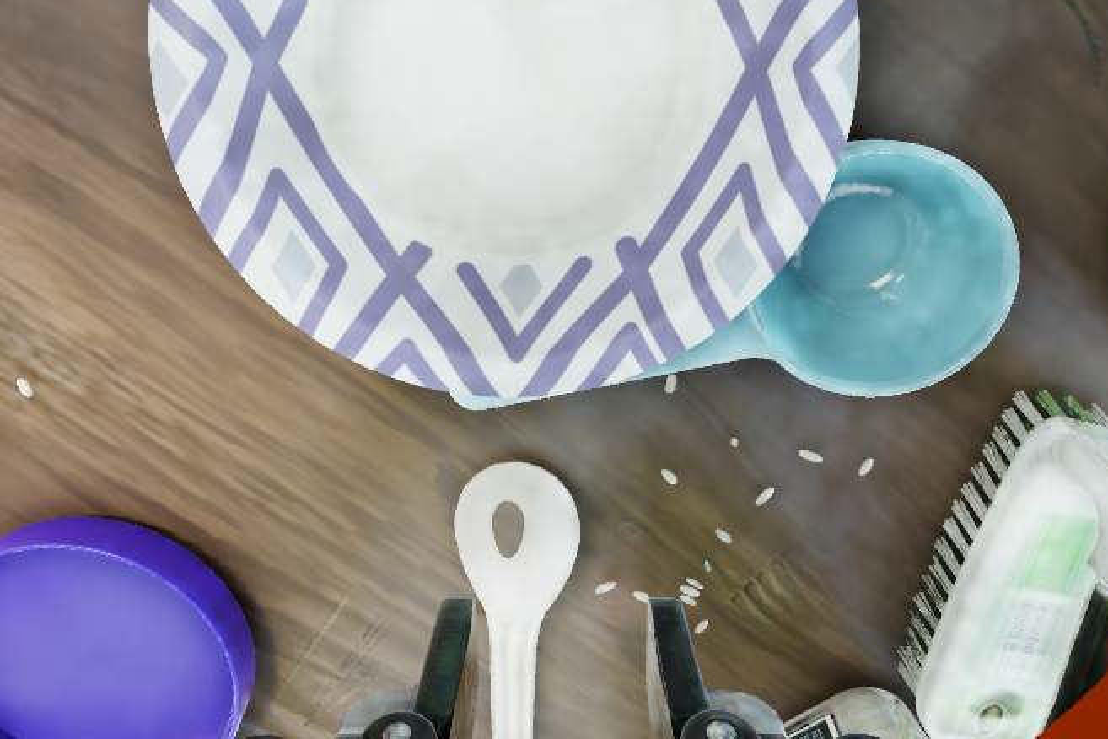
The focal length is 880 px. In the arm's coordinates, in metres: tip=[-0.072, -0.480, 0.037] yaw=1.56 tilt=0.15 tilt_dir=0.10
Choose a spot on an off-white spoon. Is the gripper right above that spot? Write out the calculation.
Off-white spoon: pixel (501, 584)
Where the gripper would land: (558, 452)
Offset right in the image ≈ -0.018 m
Offset up in the image ≈ -0.044 m
Image right, in the arm's axes = (cos(yaw), sin(yaw)) = (cos(1.56), sin(1.56)) = (0.011, 1.000)
Image up, in the arm's axes = (-sin(yaw), cos(yaw)) = (-1.000, 0.011)
Move = offset right × image right + offset up × image up = -0.018 × (0.011, 1.000) + (-0.044) × (-1.000, 0.011) = (0.044, -0.018) m
Goal = tip + move = (-0.072, -0.480) + (0.044, -0.018) = (-0.028, -0.498) m
Distance to move = √(0.044² + (-0.018)²) = 0.048 m
Lined up (within 0.02 m)? 0.048 ≥ 0.02, so no
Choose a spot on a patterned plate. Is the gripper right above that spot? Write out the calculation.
Patterned plate: pixel (621, 102)
Where the gripper would land: (558, 452)
Offset right in the image ≈ 0.016 m
Offset up in the image ≈ 0.100 m
Image right, in the arm's axes = (cos(yaw), sin(yaw)) = (cos(1.56), sin(1.56)) = (0.011, 1.000)
Image up, in the arm's axes = (-sin(yaw), cos(yaw)) = (-1.000, 0.011)
Move = offset right × image right + offset up × image up = 0.016 × (0.011, 1.000) + 0.100 × (-1.000, 0.011) = (-0.100, 0.017) m
Goal = tip + move = (-0.072, -0.480) + (-0.100, 0.017) = (-0.172, -0.463) m
Distance to move = √((-0.100)² + 0.017²) = 0.101 m
Lined up (within 0.02 m)? 0.101 ≥ 0.02, so no
